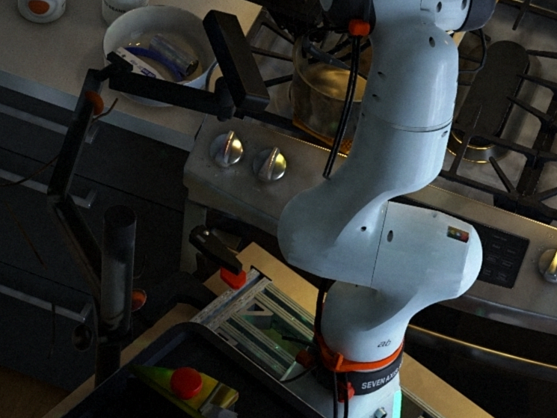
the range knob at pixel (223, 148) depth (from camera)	3.0 m.
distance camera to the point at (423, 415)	2.8 m.
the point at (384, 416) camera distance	2.7 m.
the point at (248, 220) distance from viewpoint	3.1 m.
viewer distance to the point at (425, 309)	3.1 m.
